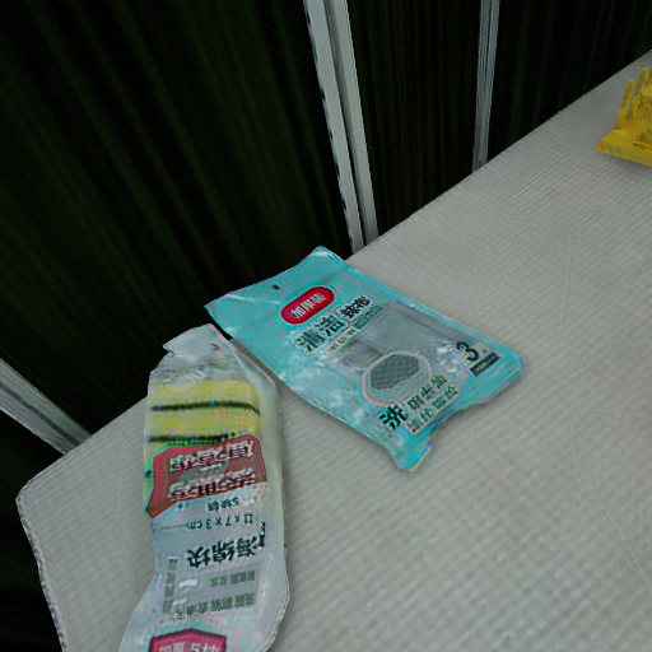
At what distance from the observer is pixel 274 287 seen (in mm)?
591

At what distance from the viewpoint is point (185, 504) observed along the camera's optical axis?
39.4 cm

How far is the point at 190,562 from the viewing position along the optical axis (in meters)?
0.377

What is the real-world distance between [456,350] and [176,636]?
0.329 meters

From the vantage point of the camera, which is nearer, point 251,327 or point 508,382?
point 508,382

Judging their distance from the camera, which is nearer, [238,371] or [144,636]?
[144,636]

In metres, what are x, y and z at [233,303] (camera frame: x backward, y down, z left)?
(-0.571, -0.025, 0.104)

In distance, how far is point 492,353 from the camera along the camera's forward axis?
49.2cm

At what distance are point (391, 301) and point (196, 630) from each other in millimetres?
352

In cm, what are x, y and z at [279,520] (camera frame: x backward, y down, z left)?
(-41.0, 15.7, 3.8)

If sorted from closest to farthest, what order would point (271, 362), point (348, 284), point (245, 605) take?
point (245, 605) < point (271, 362) < point (348, 284)

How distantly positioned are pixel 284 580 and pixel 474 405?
0.222 metres

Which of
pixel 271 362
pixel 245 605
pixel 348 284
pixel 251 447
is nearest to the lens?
pixel 245 605

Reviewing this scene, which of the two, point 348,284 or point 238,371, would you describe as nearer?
point 238,371

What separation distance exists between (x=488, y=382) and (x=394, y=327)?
0.106 m

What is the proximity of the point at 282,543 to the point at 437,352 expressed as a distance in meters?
0.221

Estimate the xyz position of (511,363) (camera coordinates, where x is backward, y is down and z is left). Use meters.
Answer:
(-0.486, 0.036, -0.177)

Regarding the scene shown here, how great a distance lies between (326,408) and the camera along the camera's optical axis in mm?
489

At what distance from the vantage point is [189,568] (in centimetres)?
37.6

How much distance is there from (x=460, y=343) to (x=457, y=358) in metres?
0.019

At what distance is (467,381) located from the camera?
1.550 feet

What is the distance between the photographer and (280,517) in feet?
1.372

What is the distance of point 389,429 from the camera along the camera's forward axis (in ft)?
1.511
